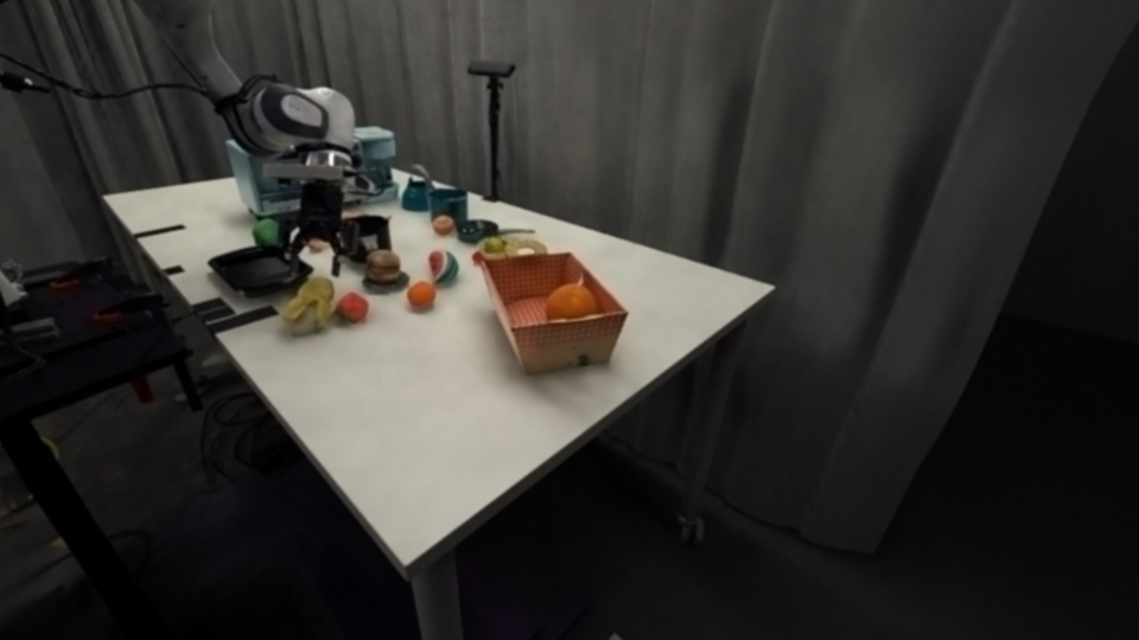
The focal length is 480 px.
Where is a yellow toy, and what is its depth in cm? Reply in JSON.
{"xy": [299, 311], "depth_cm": 82.6}
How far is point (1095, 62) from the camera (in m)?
0.779
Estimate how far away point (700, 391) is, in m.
1.402
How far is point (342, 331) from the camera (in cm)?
85.4
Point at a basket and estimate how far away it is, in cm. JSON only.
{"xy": [516, 311], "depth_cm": 90.8}
